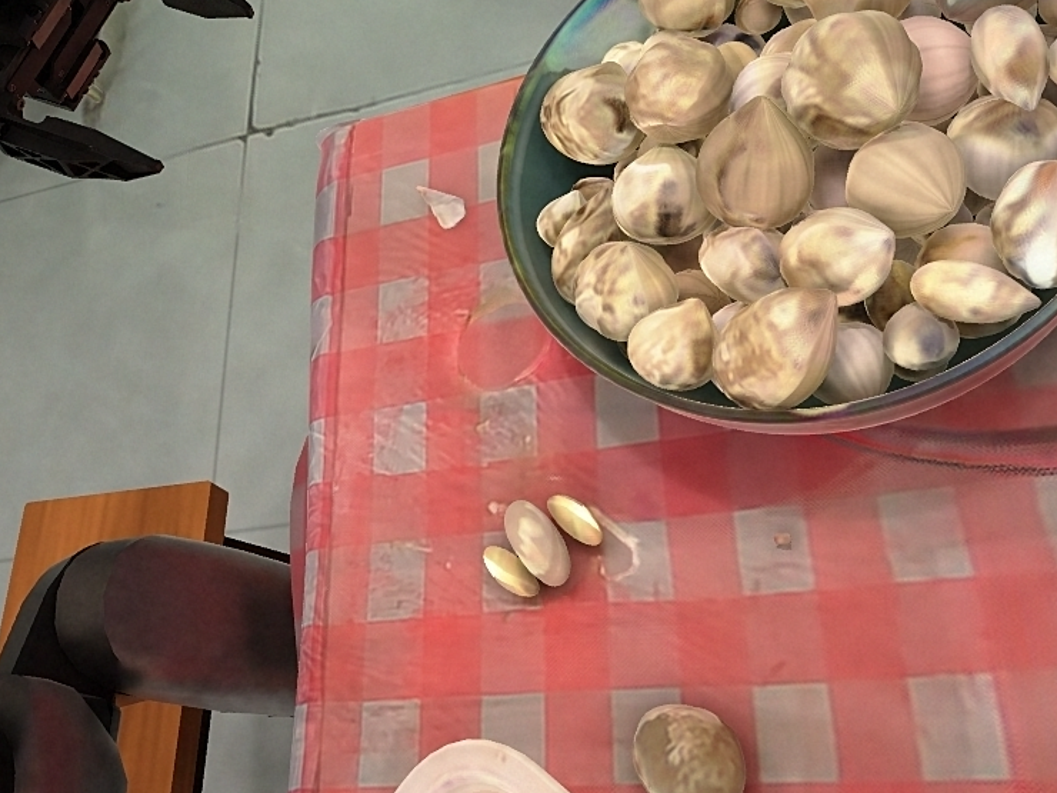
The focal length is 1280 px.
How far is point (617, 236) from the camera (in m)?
0.55
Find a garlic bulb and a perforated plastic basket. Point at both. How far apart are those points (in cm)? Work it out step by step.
Garlic bulb: pixel (1019, 70), depth: about 47.0 cm
Perforated plastic basket: pixel (489, 780), depth: about 45.1 cm
Offset in the image plane: about 32.0 cm
Depth offset = 47.0 - 45.1 = 1.9 cm
Distance = sqrt(offset in the image plane^2 + depth offset^2) = sqrt(32.0^2 + 1.9^2) = 32.1 cm
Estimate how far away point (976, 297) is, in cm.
44.3
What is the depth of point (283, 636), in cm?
78.6
